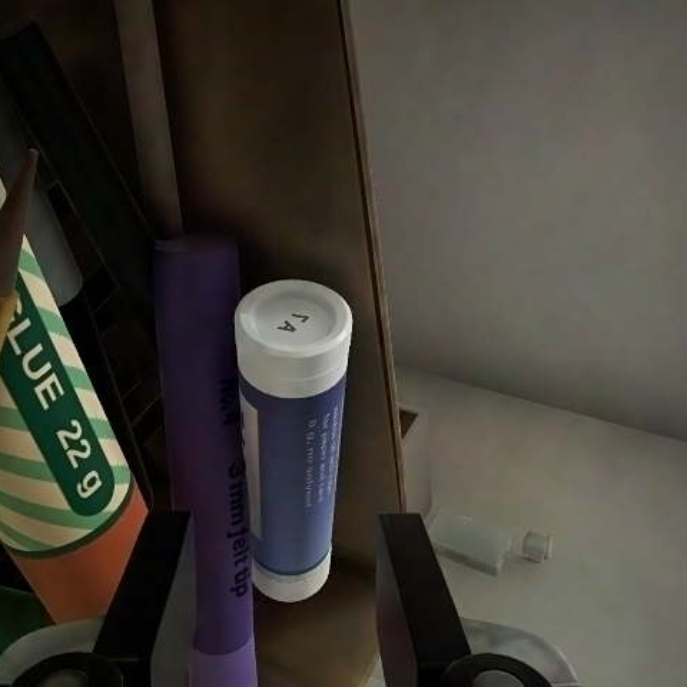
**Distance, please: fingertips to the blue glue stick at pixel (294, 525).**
1.9 inches

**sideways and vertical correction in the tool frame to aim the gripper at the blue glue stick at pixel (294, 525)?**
0.1 inches right; 0.7 inches down

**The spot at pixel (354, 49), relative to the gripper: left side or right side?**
right

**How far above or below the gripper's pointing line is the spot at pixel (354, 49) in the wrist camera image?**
3.2 inches up

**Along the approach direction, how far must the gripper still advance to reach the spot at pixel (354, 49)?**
0.5 inches

